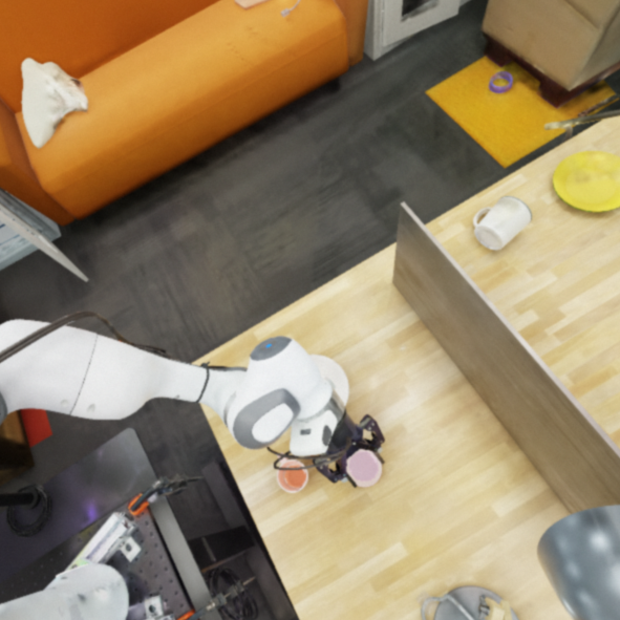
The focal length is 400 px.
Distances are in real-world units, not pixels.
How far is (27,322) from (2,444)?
1541mm

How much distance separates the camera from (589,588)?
345 millimetres

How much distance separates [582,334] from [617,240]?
0.243m

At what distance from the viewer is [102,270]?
2.024 m

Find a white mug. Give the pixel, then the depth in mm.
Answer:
[493,229], 912 mm

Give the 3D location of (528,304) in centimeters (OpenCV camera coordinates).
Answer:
(47.4, -0.1, 90.8)

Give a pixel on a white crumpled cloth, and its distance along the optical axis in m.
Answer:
[42,140], 1.814 m

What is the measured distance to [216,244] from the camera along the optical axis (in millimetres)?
1986

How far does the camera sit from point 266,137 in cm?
222.4

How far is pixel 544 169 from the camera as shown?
3.429 ft

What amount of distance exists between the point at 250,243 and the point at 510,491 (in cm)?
153.3

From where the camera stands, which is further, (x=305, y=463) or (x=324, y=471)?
(x=305, y=463)

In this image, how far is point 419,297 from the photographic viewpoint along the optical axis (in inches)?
33.90

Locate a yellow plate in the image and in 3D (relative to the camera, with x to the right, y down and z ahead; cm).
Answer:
[604, 182], at (68.1, -28.6, 100.1)

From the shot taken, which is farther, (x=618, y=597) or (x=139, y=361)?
(x=139, y=361)

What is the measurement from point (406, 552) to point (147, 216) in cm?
198.5

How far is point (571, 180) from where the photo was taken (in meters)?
1.015

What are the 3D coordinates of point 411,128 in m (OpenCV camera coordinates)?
(0.488, -0.874, 2.105)

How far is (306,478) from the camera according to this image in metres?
0.751

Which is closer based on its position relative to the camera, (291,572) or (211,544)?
(291,572)

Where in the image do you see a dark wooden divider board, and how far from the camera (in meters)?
(559, 440), 0.625 meters
